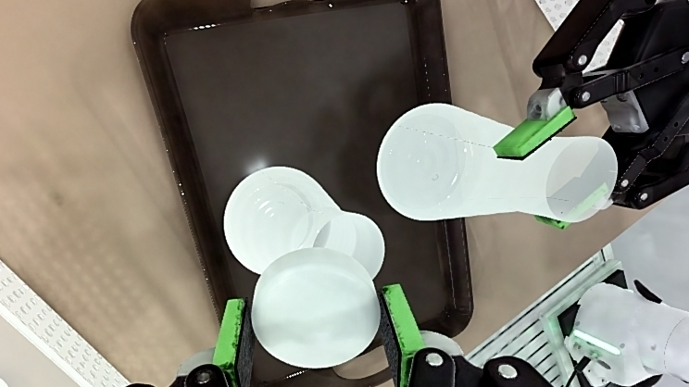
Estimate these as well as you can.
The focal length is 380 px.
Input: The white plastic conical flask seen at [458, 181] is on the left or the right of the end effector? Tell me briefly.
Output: Easy: right.
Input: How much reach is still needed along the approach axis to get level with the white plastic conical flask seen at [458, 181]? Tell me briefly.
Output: Still 12.4 centimeters.
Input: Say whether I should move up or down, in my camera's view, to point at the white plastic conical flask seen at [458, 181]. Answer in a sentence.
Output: Go up.
